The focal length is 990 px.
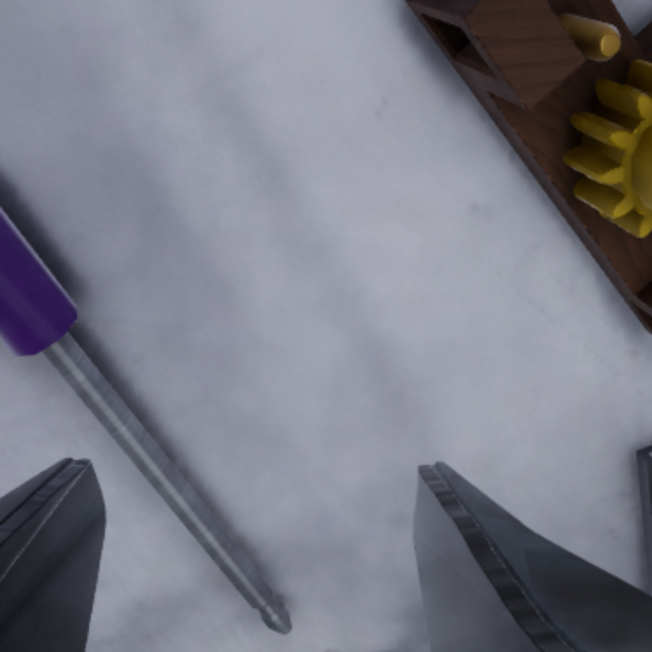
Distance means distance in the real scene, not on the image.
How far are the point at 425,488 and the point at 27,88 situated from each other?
0.15 meters

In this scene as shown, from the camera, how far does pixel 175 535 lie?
0.29 meters

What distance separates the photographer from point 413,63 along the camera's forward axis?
247 millimetres

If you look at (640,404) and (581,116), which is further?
(640,404)

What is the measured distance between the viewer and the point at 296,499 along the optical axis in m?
0.29

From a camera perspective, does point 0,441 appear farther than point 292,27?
Yes

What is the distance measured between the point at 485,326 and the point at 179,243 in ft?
0.30

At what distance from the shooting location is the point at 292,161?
25.0 centimetres

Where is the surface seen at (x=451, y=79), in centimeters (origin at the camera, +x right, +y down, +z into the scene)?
(3.2, -6.2, 25.1)

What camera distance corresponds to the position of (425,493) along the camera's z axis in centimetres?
13.1

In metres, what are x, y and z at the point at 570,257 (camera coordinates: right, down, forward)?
(0.069, -0.019, 0.281)

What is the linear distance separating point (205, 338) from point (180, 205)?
0.122ft

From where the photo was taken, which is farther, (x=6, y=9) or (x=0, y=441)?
(x=0, y=441)

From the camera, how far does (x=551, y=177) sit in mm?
251

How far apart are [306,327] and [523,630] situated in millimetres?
192

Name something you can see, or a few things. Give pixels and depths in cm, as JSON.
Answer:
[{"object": "purple-handled rod", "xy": [14, 271], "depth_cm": 22.5}, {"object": "gear", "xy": [621, 151], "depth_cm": 23.1}]

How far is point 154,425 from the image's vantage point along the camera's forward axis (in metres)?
0.27

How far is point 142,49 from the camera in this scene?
230 mm
